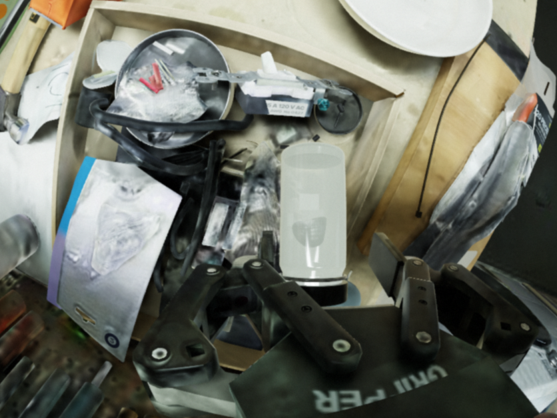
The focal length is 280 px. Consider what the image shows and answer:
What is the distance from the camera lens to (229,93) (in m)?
0.173

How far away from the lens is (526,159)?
6.65 inches

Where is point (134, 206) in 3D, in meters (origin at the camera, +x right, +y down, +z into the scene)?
(-0.104, -0.002, 0.186)

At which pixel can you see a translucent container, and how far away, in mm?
(306, 245), 172 mm

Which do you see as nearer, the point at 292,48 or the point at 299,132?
the point at 292,48

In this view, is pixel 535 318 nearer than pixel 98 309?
No

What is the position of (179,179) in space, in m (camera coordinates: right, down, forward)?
(-0.080, -0.024, 0.220)

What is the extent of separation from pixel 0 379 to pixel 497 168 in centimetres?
48.7

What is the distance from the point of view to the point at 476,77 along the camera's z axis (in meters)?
0.189

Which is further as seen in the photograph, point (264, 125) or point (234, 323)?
point (234, 323)

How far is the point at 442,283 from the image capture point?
11.2 cm

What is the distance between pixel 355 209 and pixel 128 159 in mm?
186

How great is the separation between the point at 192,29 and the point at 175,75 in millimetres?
38

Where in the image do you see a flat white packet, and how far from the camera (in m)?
[97,276], 0.192 m

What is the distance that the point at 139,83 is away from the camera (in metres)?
0.170

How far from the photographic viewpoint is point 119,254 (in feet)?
0.587

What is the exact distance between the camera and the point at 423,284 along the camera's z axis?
0.311 ft

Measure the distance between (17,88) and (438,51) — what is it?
0.373 meters

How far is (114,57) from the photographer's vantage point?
0.562ft
